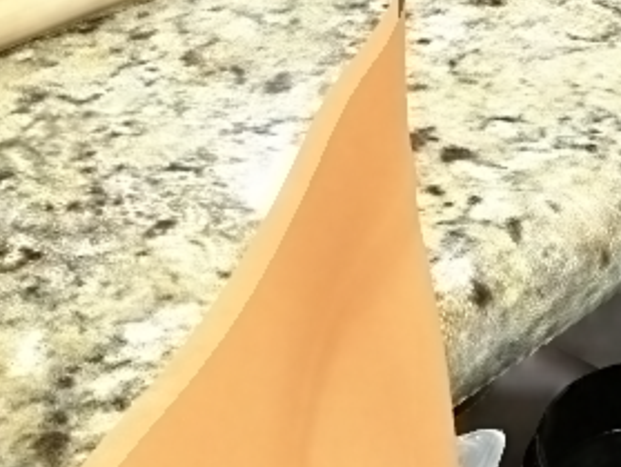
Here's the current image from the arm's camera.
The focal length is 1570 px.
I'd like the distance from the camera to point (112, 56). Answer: About 16.8 inches
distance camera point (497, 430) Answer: About 19.2 inches
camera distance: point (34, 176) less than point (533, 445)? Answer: Yes
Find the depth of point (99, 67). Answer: About 16.6 inches
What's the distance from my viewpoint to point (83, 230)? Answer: About 13.7 inches
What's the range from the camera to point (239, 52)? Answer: About 16.9 inches
